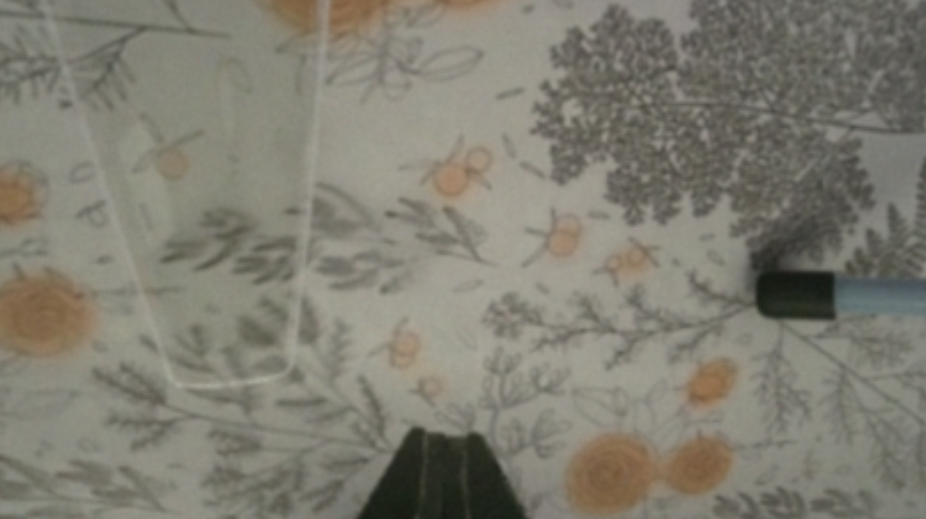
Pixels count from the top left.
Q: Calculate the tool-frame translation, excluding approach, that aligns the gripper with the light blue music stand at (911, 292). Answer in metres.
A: right 0.152 m; down 0.030 m
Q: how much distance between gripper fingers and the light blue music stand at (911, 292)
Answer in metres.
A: 0.193 m
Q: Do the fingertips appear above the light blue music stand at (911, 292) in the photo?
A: no
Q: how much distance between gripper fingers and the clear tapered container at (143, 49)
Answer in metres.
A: 0.146 m
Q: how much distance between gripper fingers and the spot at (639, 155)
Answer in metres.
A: 0.158 m
